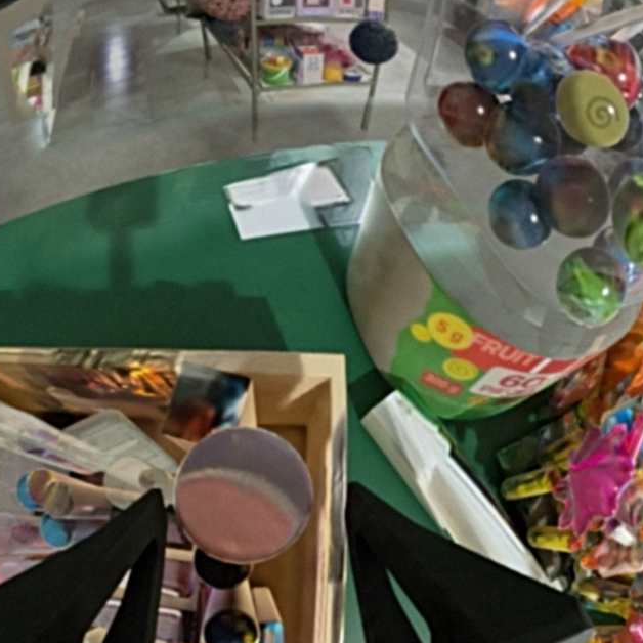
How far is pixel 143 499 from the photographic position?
8.8 centimetres

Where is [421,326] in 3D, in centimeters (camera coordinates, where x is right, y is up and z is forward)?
(5.0, -0.2, 19.8)

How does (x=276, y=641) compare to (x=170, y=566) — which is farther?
(x=170, y=566)

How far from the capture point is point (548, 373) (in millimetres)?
179

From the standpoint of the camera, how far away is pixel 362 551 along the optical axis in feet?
0.309

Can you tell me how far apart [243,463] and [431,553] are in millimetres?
51

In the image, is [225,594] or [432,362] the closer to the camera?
[225,594]

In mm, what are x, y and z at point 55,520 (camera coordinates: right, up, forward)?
(-104, -78, 119)

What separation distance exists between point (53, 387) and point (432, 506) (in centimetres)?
22.0

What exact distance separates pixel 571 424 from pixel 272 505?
0.265 metres

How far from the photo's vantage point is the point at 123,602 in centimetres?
7.3

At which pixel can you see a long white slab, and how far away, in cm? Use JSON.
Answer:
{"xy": [416, 448], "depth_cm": 21.4}

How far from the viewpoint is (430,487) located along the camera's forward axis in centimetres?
20.4

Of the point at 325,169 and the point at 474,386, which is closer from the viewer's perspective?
the point at 474,386

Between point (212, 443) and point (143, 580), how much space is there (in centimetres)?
4.2

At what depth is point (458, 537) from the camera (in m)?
0.200

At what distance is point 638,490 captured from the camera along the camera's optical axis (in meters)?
0.140

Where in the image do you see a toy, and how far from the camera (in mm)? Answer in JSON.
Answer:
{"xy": [608, 636], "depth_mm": 132}

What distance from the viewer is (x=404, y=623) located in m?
0.079
